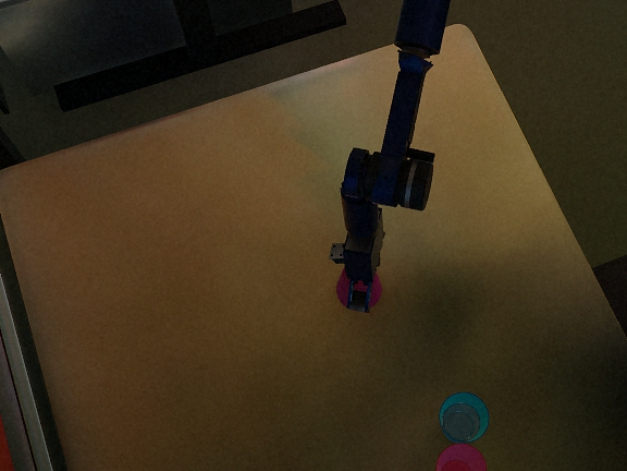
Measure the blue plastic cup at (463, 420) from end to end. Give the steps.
Physical size ≈ 8.1 cm
Opposite edges: (463, 392), (463, 442)
Size in the image = 442 - 392 = 50 px
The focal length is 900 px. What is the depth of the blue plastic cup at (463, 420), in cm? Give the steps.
Depth = focal length · physical size / size in the image = 900 · 8.1 / 50 = 145.8 cm
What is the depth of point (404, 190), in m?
1.110
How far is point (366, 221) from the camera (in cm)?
121.0
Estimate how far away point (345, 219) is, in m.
1.223
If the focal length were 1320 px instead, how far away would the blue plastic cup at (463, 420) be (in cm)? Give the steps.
Depth = focal length · physical size / size in the image = 1320 · 8.1 / 50 = 213.8 cm
